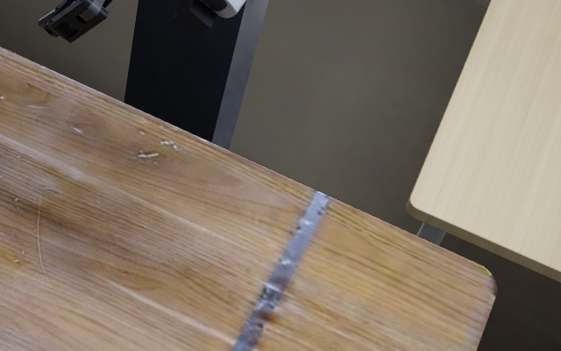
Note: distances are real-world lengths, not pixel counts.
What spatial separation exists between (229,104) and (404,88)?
94.7 cm

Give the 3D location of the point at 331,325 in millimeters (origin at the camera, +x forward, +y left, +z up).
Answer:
(1292, -53, -155)

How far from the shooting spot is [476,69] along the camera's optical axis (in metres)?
1.891

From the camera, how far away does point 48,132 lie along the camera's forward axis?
53.73 inches

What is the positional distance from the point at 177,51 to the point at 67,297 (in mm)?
513

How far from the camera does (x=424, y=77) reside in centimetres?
270.7

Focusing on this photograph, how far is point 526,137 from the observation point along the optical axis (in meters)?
1.831

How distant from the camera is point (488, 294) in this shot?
1.352 meters

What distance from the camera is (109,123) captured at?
4.552 feet

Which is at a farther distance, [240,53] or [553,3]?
[553,3]

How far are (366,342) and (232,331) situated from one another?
0.461ft

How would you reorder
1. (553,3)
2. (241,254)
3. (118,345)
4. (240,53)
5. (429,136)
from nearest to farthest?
(118,345) < (241,254) < (240,53) < (553,3) < (429,136)

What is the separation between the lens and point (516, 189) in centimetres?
177.0

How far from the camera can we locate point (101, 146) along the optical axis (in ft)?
4.486

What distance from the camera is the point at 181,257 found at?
1.305 m

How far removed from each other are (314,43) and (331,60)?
0.058 meters

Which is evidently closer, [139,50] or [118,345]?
[118,345]

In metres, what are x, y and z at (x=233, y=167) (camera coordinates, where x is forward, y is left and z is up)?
(1.385, 0.052, 0.009)

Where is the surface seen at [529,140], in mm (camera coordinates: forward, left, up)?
(1828, -365, 51)

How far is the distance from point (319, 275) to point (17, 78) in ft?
1.335

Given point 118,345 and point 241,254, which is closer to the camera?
point 118,345

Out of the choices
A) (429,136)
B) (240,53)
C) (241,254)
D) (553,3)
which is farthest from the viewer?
(429,136)

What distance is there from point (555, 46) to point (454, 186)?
349 mm
